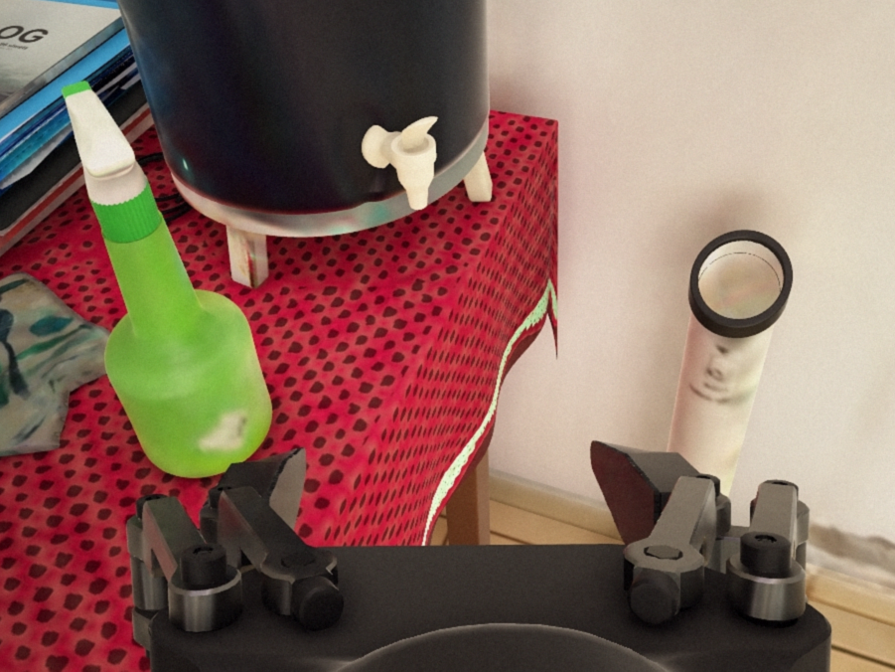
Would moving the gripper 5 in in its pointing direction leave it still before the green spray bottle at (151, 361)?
yep
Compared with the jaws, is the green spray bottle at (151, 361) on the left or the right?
left
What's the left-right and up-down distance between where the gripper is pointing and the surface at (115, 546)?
left: 6.9 in and down: 4.9 in
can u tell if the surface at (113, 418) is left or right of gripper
left
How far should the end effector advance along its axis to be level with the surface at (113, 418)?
12.0 in
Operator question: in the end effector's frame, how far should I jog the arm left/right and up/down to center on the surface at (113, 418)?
left: 7.9 in and down: 2.8 in
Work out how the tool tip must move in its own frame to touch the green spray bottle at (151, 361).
left: 5.8 in, down: 0.7 in and forward: 8.7 in
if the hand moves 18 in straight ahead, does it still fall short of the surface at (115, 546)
nope
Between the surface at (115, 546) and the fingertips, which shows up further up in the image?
the fingertips
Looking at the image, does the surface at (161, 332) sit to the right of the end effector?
nope
